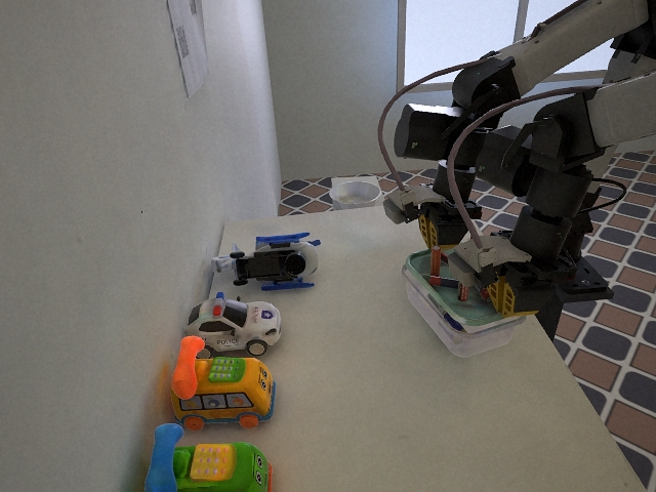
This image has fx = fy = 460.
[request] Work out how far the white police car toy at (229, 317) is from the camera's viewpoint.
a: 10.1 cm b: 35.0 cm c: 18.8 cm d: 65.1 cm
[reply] d: 65.1 cm
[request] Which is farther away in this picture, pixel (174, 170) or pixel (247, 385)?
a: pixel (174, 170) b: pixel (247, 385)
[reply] a: pixel (174, 170)
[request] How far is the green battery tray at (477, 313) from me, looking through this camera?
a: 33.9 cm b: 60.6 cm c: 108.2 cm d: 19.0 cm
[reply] b: 60.6 cm
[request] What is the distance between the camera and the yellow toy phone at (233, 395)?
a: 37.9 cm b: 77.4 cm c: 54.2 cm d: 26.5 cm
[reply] c: 54.2 cm
